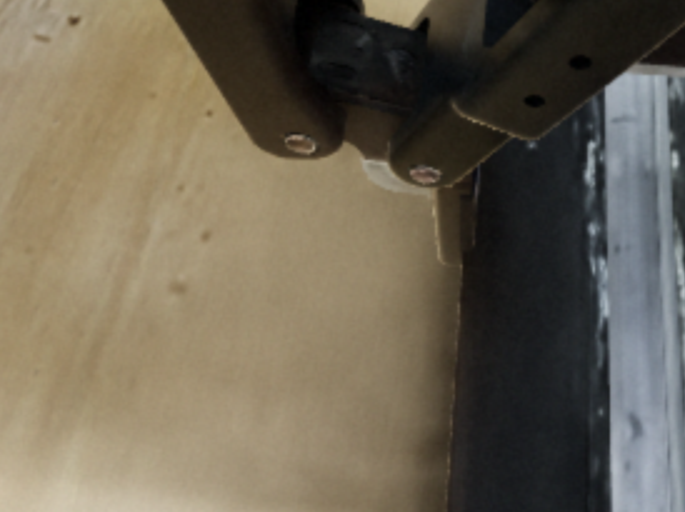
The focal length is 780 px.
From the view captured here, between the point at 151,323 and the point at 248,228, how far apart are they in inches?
1.12

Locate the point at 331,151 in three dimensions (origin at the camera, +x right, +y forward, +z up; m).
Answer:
(-0.001, 0.116, 0.015)

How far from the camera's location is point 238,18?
0.09 meters

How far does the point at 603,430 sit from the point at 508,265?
0.114 feet

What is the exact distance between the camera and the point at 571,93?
0.284 feet

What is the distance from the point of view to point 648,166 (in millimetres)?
162

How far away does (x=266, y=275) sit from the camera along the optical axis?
0.17 m

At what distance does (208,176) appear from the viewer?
187 mm

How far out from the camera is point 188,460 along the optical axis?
162 mm

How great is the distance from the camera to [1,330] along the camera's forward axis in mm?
178

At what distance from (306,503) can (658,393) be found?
71mm

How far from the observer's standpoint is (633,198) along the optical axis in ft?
0.52

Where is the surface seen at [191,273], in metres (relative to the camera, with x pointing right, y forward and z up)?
(-0.031, 0.178, -0.004)

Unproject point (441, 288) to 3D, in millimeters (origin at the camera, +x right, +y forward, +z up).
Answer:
(22, 169, -7)

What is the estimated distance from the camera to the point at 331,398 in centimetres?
16.2

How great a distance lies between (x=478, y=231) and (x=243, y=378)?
0.189ft
